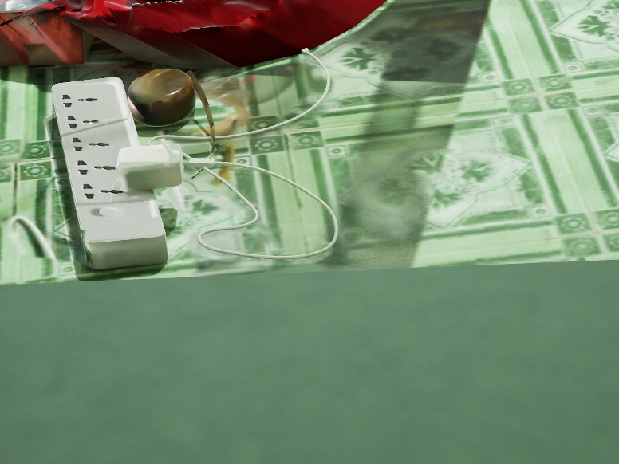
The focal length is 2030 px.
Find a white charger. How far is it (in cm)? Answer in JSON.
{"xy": [164, 168], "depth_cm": 231.3}
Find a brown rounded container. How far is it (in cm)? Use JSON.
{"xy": [158, 108], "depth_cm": 250.6}
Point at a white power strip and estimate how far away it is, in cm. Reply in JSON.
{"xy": [129, 235], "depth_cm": 225.6}
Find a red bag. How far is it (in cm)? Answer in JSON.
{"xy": [250, 11], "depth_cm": 263.1}
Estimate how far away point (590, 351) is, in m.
2.064
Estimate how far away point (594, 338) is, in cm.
208.2
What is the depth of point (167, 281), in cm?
223.2
